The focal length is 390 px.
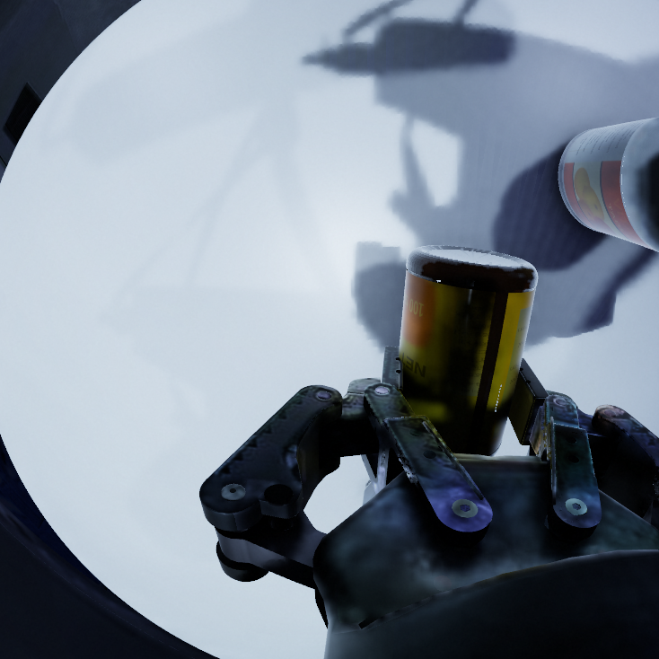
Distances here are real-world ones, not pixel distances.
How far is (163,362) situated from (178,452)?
3.03 inches

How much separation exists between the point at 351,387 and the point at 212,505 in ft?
0.231

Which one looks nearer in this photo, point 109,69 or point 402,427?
point 402,427

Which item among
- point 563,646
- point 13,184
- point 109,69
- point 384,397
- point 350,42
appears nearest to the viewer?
point 563,646

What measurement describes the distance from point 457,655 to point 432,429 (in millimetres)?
67

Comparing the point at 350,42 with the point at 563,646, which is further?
the point at 350,42

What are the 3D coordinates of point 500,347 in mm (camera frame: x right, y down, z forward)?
(58, 6, 123)

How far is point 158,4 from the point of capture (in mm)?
162

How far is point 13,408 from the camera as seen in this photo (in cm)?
30.6

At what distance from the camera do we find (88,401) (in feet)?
0.906

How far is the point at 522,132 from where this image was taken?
16.1 cm

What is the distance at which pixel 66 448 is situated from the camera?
1.008ft

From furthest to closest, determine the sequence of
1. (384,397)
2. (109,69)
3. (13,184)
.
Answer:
(13,184) → (109,69) → (384,397)

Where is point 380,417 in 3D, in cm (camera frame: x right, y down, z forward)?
(1.4, 2.5, 10.7)

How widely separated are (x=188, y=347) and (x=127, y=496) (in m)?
0.190

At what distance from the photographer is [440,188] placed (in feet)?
0.592

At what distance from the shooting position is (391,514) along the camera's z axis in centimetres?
7.5

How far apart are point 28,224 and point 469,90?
30.3 centimetres

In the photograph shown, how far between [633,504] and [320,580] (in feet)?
0.320

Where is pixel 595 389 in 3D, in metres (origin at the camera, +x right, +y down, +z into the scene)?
(0.165, 0.036, 0.202)

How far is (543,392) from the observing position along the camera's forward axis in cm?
12.5

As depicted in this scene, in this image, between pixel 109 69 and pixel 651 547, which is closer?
pixel 651 547

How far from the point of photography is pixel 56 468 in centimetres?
32.6
